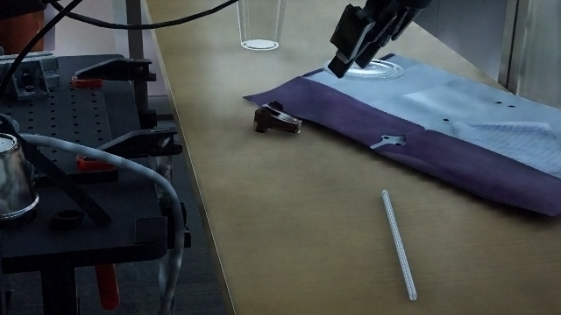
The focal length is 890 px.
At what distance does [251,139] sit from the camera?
1.04 meters

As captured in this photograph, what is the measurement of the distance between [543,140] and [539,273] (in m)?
0.30

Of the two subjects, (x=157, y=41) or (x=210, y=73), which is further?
(x=157, y=41)

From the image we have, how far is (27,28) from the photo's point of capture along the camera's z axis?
7.123 ft

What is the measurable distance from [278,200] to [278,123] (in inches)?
7.25

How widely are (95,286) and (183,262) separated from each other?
0.763ft

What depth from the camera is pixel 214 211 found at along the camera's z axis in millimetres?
868

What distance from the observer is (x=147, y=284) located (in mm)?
2131

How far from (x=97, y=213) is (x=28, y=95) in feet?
1.07

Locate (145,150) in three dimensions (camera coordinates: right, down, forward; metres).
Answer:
(-0.142, -0.008, 0.935)

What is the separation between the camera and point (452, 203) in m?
0.90

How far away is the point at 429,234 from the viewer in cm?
83.6

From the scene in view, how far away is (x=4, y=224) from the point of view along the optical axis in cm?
81.3

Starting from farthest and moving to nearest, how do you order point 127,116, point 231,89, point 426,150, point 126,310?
point 126,310, point 231,89, point 127,116, point 426,150

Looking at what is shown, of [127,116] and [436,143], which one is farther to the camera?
[127,116]

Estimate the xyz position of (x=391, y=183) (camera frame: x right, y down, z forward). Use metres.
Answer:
(0.117, 0.027, 0.939)

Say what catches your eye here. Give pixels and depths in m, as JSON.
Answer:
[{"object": "small dark staple remover", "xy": [273, 117], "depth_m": 1.057}, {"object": "white straw", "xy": [408, 282], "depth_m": 0.742}, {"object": "light grey-blue cable", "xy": [79, 148], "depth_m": 0.877}]

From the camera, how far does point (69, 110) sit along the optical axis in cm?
107.8
